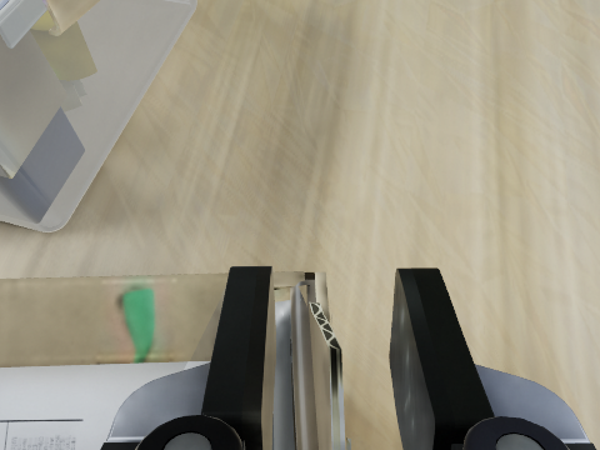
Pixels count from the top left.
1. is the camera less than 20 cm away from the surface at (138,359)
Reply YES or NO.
YES
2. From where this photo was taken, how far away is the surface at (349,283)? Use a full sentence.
The distance from the camera to the surface at (349,283) comes out to 26.8 cm.
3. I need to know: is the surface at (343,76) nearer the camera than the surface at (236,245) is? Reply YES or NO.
NO
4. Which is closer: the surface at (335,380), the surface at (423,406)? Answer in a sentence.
Of the surface at (335,380) and the surface at (423,406), the shallower in depth is the surface at (423,406).
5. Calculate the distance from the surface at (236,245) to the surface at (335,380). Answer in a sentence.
distance from the surface at (236,245) to the surface at (335,380) is roughly 16.8 cm
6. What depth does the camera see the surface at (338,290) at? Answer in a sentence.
From where the picture was taken, the surface at (338,290) is about 26.6 cm away.
